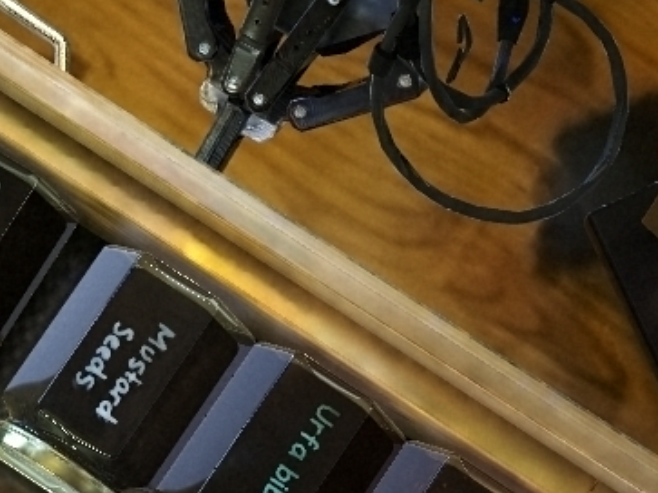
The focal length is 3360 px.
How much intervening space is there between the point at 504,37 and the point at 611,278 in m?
0.88

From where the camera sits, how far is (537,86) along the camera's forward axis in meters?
2.27

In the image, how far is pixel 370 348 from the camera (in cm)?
137.6

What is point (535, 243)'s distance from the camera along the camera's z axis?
2.25m

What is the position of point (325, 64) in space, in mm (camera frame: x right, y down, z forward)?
(-2, -123, 2273)

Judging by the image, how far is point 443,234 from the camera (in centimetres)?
225.3

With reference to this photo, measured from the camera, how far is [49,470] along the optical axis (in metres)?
1.37

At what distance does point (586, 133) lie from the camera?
2269 millimetres

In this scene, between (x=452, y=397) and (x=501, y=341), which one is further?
(x=501, y=341)

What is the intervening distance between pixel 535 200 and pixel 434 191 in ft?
3.31

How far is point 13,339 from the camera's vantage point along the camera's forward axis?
1448 mm

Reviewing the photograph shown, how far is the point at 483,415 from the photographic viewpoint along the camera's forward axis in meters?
1.37

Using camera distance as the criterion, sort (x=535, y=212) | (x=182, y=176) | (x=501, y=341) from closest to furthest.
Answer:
(x=535, y=212), (x=182, y=176), (x=501, y=341)

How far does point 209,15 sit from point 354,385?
16.7 centimetres

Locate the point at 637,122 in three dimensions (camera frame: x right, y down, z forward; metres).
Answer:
(0.209, -0.084, 2.272)

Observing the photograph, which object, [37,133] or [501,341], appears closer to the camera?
[37,133]

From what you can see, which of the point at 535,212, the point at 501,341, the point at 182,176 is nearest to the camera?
the point at 535,212

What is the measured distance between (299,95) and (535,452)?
0.580ft

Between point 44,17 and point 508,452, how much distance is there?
0.97m

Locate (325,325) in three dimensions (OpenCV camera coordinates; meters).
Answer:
(-0.001, 0.032, 1.378)

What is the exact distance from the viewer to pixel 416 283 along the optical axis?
2.25 meters

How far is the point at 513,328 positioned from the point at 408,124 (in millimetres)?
156
